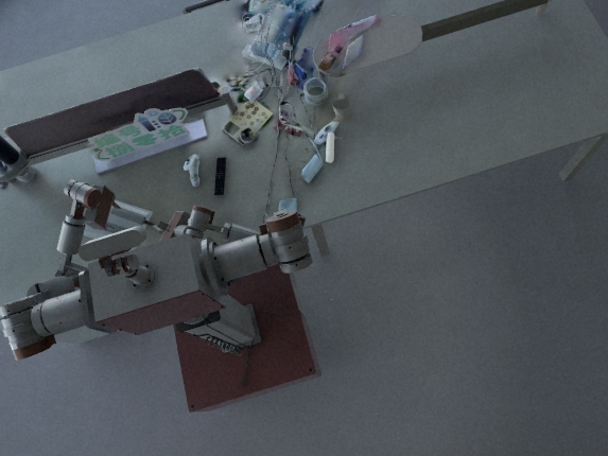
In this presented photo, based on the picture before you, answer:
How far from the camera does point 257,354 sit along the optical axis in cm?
228.4

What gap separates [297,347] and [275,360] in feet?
0.367

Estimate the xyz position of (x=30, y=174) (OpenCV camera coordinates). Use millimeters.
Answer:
(-1159, -227, 2193)

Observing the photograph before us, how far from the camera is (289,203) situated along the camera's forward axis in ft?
6.620

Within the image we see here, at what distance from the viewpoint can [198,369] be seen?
2.297 m

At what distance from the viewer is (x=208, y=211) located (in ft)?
5.899

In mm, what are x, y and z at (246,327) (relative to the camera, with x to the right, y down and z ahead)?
(-241, 417, 2165)

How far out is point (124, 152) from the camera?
2170mm

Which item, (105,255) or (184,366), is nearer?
(105,255)

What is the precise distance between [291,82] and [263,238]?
1020 mm

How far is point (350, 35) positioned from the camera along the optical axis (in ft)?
6.779

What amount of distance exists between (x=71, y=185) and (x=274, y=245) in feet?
2.636

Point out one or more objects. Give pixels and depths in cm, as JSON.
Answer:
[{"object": "cup", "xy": [341, 108], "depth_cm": 214.1}, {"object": "flower print card", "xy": [258, 117], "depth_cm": 217.4}, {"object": "black tumbler", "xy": [12, 154], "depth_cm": 204.3}, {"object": "long black remote control", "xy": [222, 173], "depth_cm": 209.8}]

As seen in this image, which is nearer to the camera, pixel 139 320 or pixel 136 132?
pixel 139 320

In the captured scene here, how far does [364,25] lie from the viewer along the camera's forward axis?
2073mm

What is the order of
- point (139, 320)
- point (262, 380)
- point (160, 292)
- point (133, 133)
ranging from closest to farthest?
point (160, 292)
point (139, 320)
point (133, 133)
point (262, 380)

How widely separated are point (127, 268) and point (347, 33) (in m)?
1.356

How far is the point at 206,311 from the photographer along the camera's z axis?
1554mm
